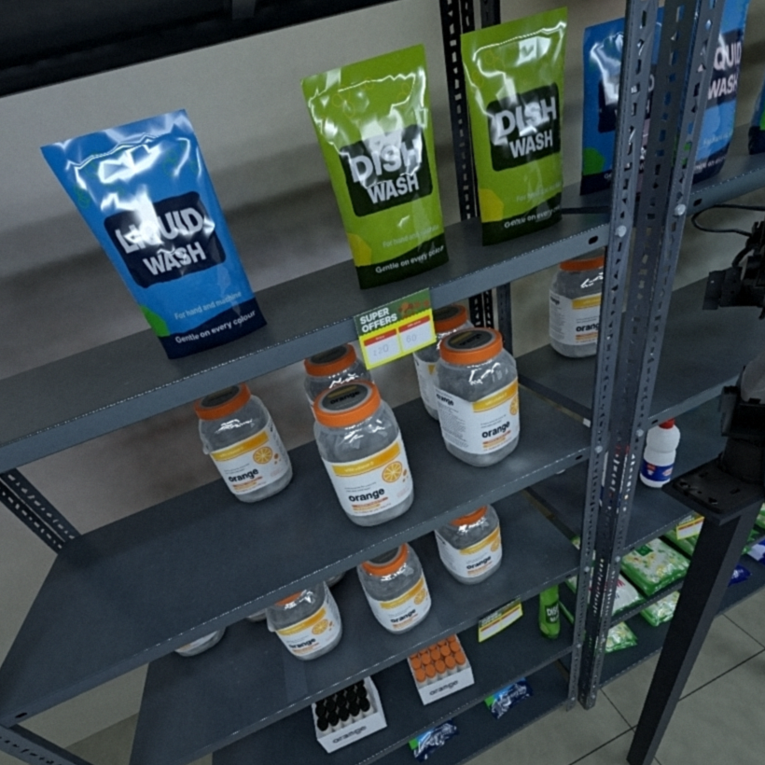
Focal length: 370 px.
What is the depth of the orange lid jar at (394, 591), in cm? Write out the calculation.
Real size ≈ 14.3 cm
Edges: (369, 604), (425, 578)
Size in the image = √((425 - 369)² + (604 - 578)²) = 62 px
Depth = focal length × real size / size in the image = 370 × 14.3 / 62 = 85.3 cm
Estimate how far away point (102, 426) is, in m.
0.414
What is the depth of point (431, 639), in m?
0.852
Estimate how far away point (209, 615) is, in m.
0.603
